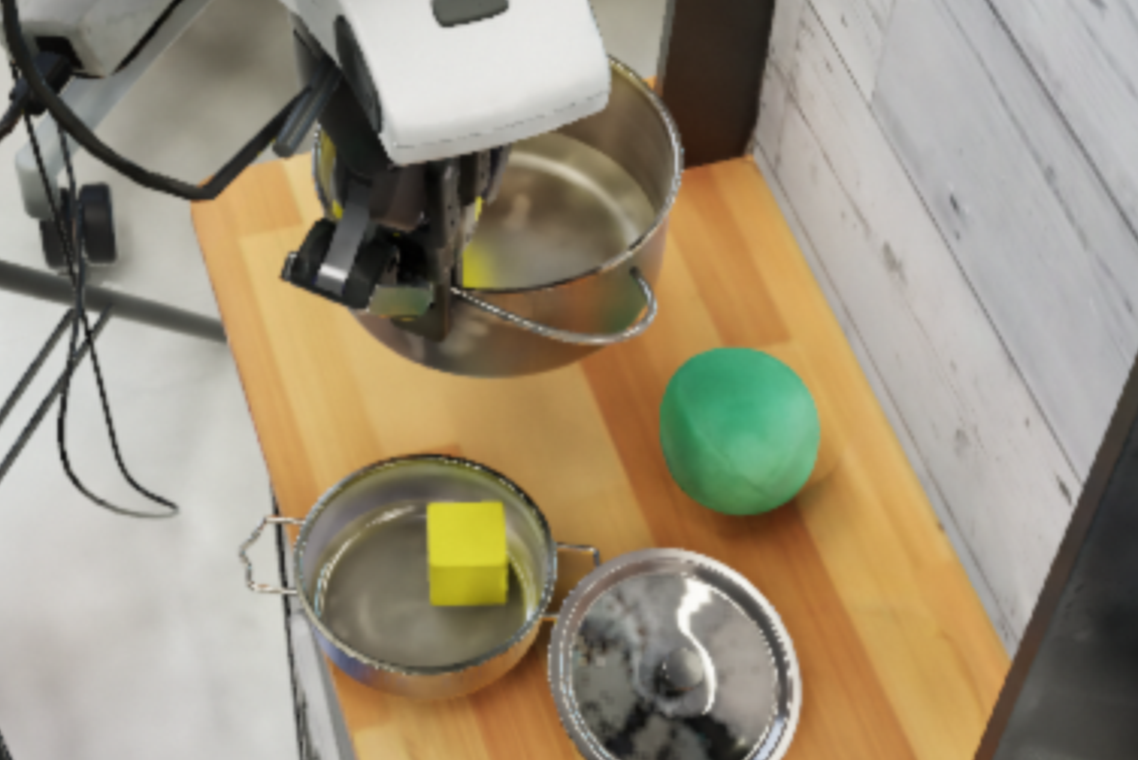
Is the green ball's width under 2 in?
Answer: No
